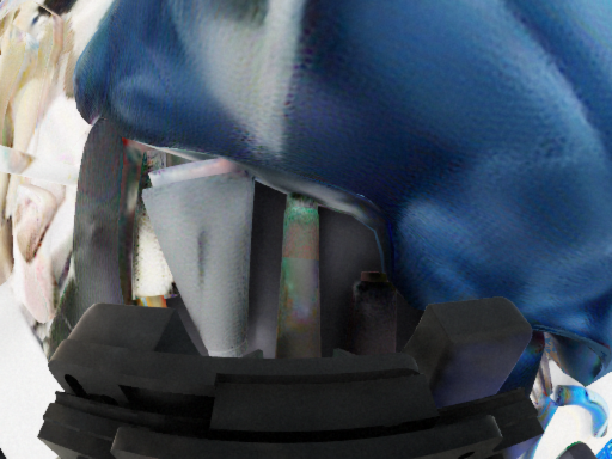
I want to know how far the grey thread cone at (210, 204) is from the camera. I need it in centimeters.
~13.9cm
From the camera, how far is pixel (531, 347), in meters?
~0.098m
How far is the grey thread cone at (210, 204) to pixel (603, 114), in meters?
~0.157m
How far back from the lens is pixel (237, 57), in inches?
~3.6in
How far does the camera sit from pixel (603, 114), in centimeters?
~5.9cm
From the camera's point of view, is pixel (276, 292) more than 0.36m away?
No
